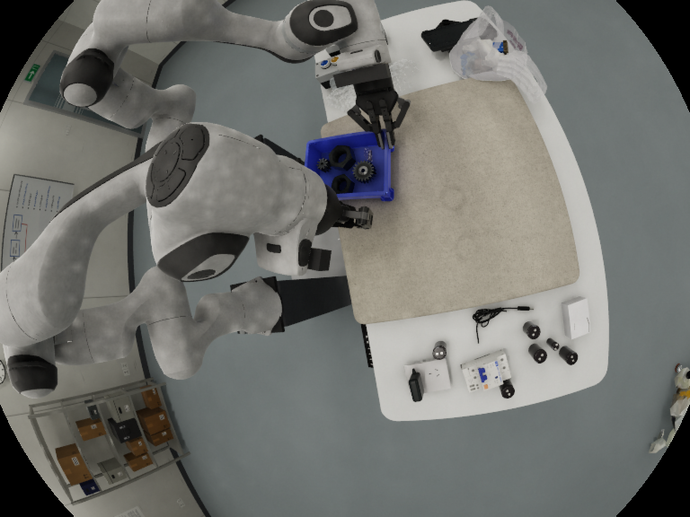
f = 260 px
- How far is the cloth covered board @ 496,169 from where the picture was taken?
- That's 0.451 meters.
- I'm trying to tell which is farther from the camera, the white circuit breaker @ 474,374 or the big black nut @ 333,153.
- That's the big black nut.
- depth of the spot at 361,414
- Roughly 1.344 meters from the viewpoint.
